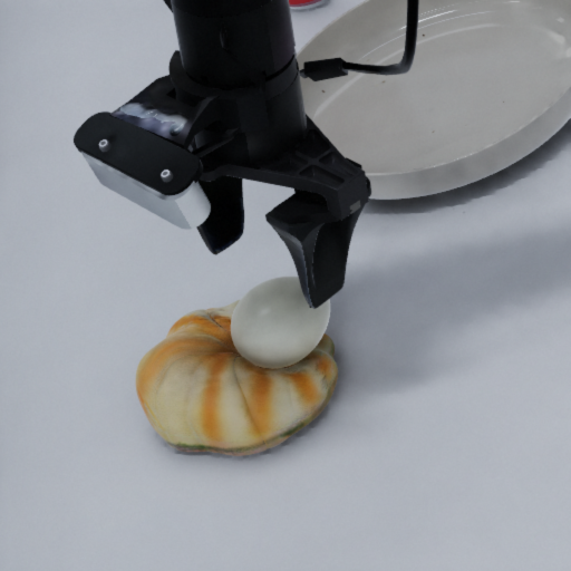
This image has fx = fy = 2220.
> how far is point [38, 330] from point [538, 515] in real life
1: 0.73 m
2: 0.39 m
2
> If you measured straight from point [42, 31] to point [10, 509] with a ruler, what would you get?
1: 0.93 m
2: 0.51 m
2
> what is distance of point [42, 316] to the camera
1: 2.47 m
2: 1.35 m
2
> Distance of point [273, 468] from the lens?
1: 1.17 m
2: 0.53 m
1
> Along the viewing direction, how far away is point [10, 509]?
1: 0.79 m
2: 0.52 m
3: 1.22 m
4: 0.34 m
3
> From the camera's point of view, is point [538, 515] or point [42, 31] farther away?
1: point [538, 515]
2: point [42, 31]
2
